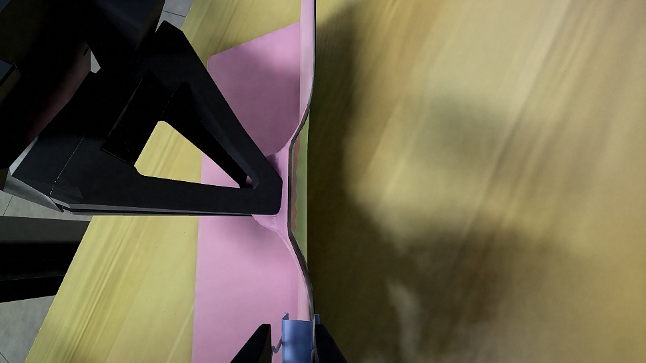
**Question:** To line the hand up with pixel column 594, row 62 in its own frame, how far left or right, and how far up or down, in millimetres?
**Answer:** Go 194 mm right and 88 mm up.

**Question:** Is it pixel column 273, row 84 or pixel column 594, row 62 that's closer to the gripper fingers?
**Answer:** Pixel column 273, row 84 is the nearer one.

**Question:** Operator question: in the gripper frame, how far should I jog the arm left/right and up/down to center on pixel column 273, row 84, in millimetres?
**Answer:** It's 23 mm left and 72 mm up.

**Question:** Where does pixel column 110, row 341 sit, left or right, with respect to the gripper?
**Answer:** From what I can see, left.

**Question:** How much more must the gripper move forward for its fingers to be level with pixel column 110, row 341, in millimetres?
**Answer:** Approximately 172 mm.

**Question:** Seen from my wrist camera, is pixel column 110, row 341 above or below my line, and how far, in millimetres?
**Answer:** Move 161 mm down.

